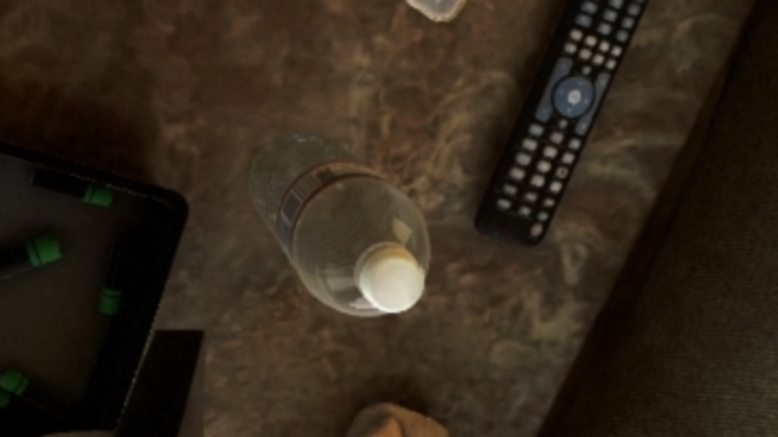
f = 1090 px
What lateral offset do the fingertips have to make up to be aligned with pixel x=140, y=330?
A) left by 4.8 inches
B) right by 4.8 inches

A)

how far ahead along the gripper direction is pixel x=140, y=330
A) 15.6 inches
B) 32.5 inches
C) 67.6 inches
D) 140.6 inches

A)

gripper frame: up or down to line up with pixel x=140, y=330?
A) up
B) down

B)

